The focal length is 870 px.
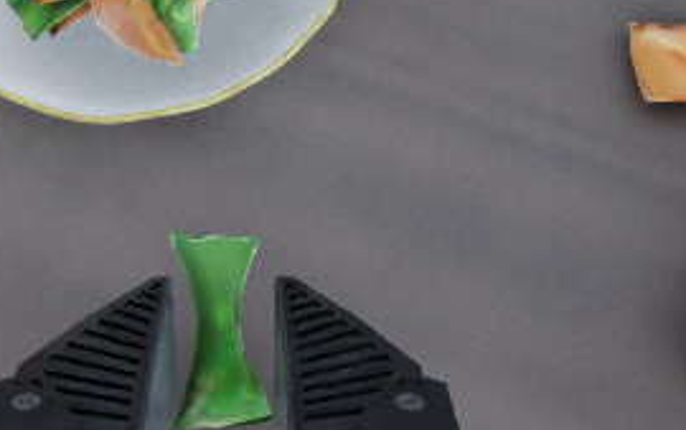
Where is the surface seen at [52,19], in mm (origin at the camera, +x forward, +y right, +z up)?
(285, -99, 67)

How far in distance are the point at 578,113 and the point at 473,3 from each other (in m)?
0.055

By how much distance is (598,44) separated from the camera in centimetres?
31.3

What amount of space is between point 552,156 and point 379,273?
71mm

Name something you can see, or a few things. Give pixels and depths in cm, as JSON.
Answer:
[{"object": "green candy", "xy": [237, 393], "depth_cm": 19.7}]

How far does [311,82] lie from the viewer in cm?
30.3

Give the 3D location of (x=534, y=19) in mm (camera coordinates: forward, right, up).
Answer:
(317, 68, 70)

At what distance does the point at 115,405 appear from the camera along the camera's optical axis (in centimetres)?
15.2

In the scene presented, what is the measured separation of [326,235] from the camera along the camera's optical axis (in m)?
0.279

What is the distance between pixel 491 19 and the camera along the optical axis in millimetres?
317

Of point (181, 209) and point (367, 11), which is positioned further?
point (367, 11)

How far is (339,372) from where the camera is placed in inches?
6.44

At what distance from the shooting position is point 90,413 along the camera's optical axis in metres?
0.149

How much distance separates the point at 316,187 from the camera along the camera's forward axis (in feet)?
0.939

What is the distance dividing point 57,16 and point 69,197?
0.062 meters

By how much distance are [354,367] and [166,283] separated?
0.049m

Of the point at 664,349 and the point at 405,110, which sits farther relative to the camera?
the point at 405,110

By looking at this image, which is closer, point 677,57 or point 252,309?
point 252,309
